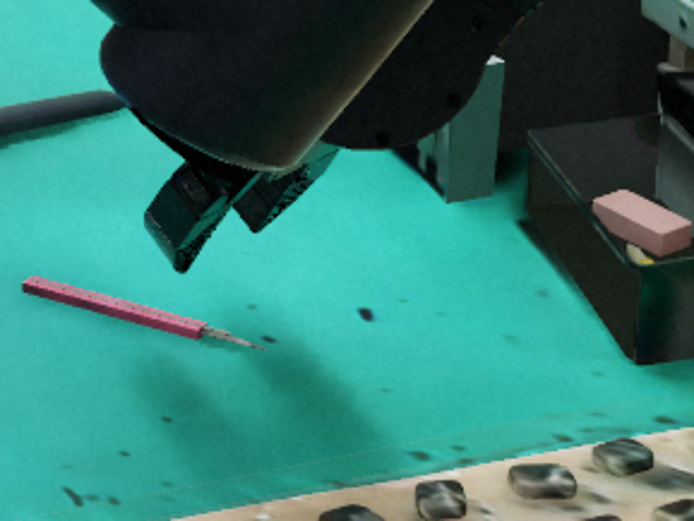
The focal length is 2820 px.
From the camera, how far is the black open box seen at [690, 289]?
1.44 meters
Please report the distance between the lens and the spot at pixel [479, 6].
0.99 meters
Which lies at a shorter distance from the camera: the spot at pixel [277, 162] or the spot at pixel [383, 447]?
The spot at pixel [277, 162]
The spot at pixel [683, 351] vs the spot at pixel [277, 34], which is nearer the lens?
The spot at pixel [277, 34]
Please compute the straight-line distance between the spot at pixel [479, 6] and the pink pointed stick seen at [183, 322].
0.52 meters
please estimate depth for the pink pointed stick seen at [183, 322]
1.47 meters
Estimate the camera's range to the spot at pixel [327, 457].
1.36 meters
